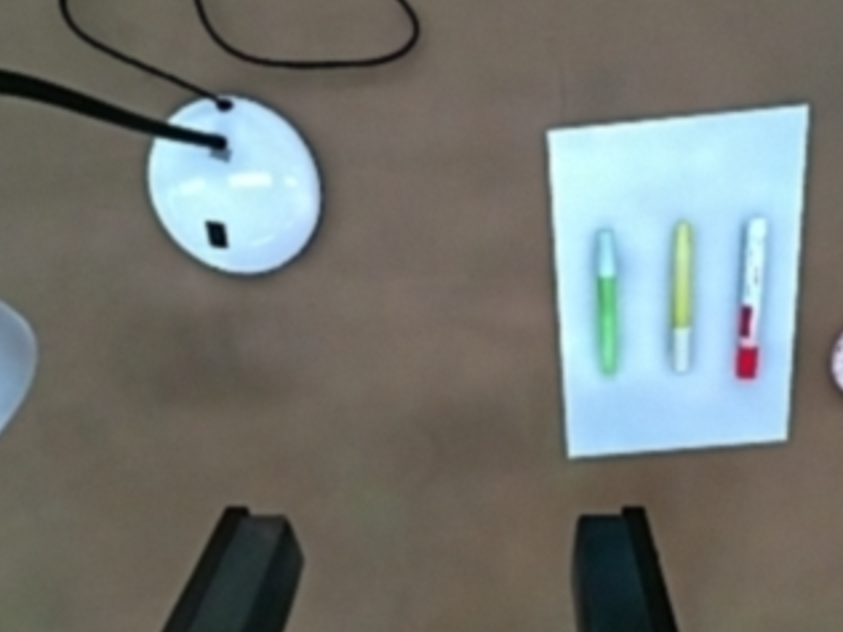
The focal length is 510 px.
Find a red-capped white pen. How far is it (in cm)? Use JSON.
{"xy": [748, 294], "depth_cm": 44.4}
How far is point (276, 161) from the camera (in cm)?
40.1
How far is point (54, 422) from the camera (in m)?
0.490
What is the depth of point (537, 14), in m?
0.401
